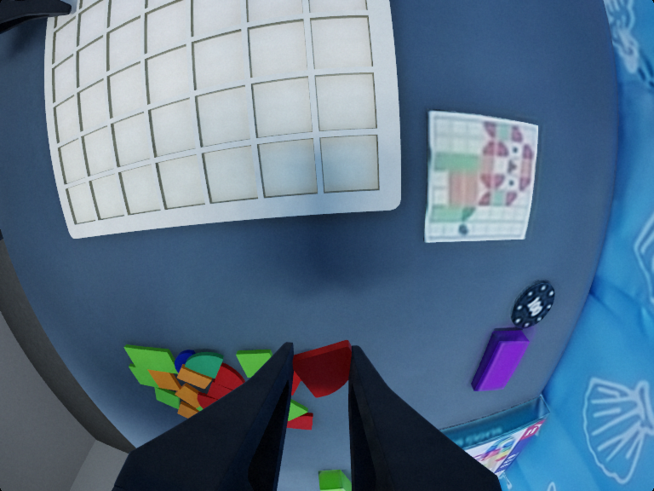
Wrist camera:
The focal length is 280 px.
Along the viewing direction, how far away is the pattern card at pixel <472, 171> (mm)?
=> 125mm
In this picture, how far from the camera is the purple block at pixel <497, 373> (mm)?
=> 174mm
Estimate the distance between the camera and the black round chip at pixel <530, 307>. (in mm)
=> 157mm
Taking the red quarter circle tile at pixel <322, 366> as the closer one, how much farther is the green square tile at pixel <163, 393> (mm)?
=> 103mm
Which one's nearer, pixel <375, 90> or pixel <357, 210>?
=> pixel <375, 90>
depth from camera for pixel <464, 148>
(in mm)
=> 121mm
Report the depth value at pixel <459, 118>. (in mm)
=> 115mm
Report the depth value at pixel <276, 357>. (in mm)
=> 86mm
